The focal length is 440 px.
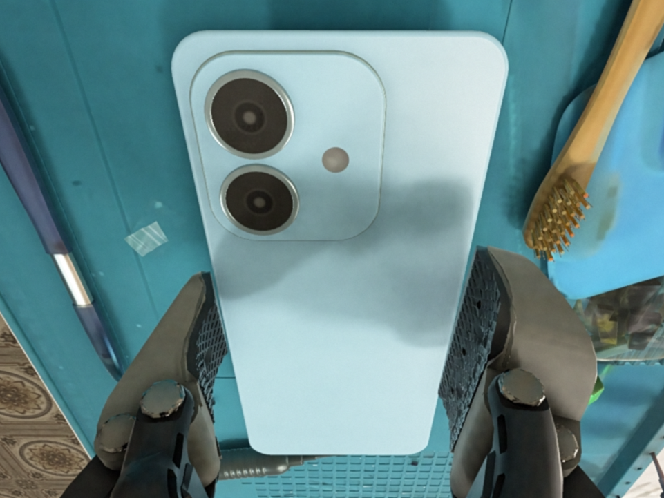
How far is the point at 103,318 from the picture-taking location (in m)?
0.17

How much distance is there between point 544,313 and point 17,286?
0.18m

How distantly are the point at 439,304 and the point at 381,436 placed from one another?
7.5 cm

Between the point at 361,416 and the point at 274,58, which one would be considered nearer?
the point at 274,58

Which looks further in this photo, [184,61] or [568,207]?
[568,207]

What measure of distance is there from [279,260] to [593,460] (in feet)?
0.73

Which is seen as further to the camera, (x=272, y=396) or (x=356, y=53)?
(x=272, y=396)

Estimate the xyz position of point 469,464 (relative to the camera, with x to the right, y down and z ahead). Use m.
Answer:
(0.030, 0.046, 0.093)

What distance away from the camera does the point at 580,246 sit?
145 mm

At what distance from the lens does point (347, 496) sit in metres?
0.26

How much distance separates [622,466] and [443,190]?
0.703ft

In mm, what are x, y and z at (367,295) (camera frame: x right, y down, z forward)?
(11, 14, 134)

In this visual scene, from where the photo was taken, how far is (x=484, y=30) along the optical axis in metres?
0.12

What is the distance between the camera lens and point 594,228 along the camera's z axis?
14.0 centimetres

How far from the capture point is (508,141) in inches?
5.18

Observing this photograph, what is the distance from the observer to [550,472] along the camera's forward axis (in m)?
0.07

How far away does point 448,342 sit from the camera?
0.15 metres
